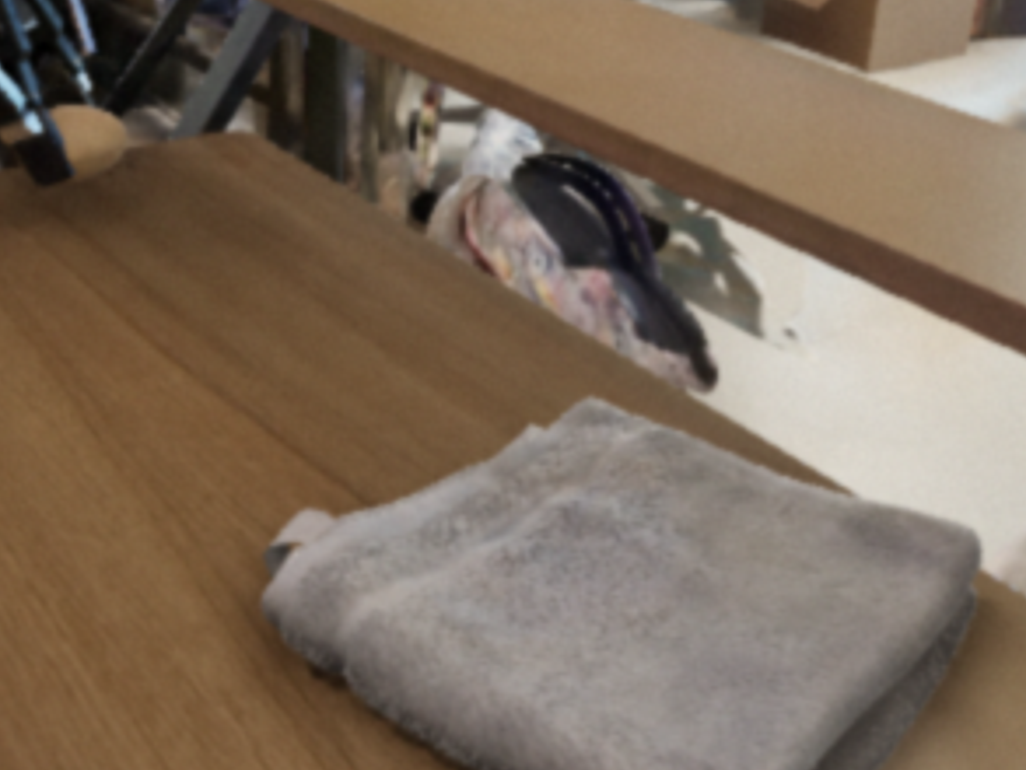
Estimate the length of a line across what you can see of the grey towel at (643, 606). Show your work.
True span ≈ 17.6 cm
Edge pixels: (427, 487), (898, 748)
Apparent span = √((898 − 427)² + (748 − 487)²) = 538 px
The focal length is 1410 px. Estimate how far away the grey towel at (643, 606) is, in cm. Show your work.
Depth = focal length × true span ÷ apparent span = 1410 × 17.6 ÷ 538 = 46.1 cm
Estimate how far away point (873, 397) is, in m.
2.06
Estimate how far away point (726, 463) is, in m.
0.51
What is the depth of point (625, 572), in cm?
44.4
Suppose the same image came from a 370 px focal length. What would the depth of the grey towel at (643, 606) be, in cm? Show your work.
Depth = focal length × true span ÷ apparent span = 370 × 17.6 ÷ 538 = 12.1 cm
